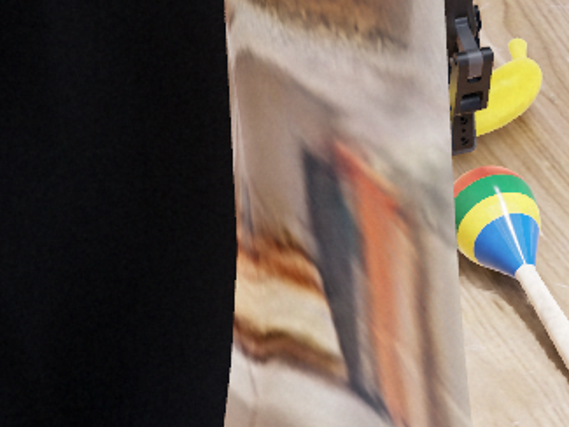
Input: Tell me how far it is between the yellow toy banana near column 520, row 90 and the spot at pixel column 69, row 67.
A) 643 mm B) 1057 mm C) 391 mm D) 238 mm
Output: B
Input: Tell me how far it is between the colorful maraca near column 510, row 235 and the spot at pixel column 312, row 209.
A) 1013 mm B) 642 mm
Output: A
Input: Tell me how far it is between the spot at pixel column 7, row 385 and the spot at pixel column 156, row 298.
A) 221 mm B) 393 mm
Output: A
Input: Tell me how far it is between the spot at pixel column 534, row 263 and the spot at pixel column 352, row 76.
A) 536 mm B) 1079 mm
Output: B
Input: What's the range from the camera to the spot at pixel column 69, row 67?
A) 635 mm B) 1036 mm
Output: B
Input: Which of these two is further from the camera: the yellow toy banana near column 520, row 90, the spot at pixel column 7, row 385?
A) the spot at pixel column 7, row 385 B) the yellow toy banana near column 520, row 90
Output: B
